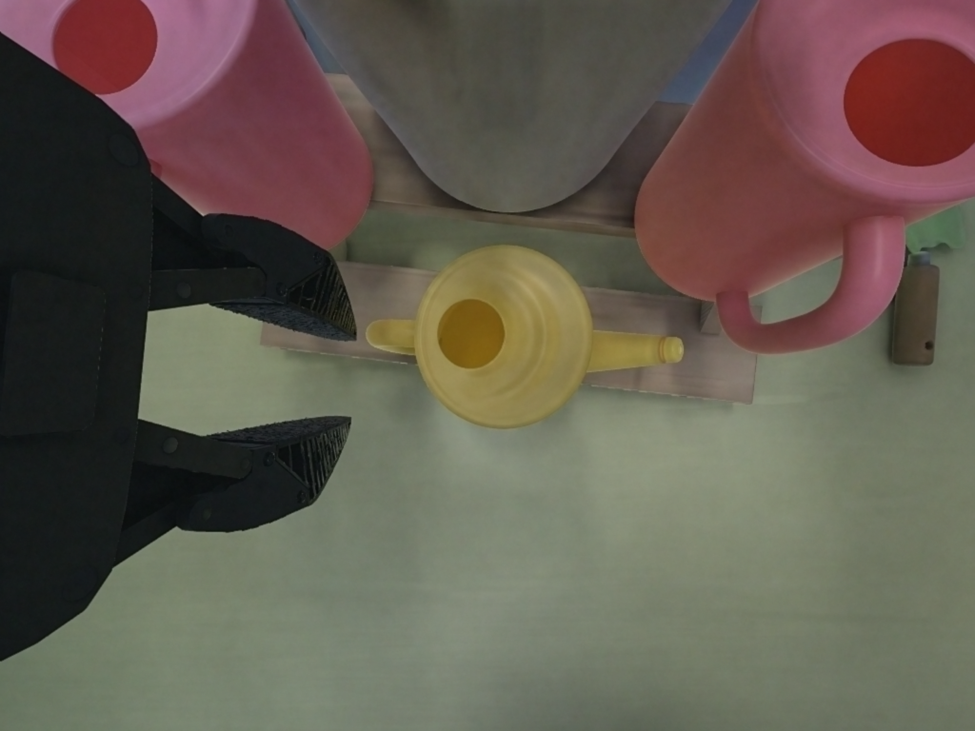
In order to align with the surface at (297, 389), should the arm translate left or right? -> left
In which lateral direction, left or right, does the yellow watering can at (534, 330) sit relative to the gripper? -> right
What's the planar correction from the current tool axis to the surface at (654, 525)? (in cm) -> 19.4 right; 12.7 down
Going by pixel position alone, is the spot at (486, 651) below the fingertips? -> yes
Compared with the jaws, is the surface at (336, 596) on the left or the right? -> left
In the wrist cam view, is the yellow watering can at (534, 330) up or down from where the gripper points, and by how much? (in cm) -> 2.6 up
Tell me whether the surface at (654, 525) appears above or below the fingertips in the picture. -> below
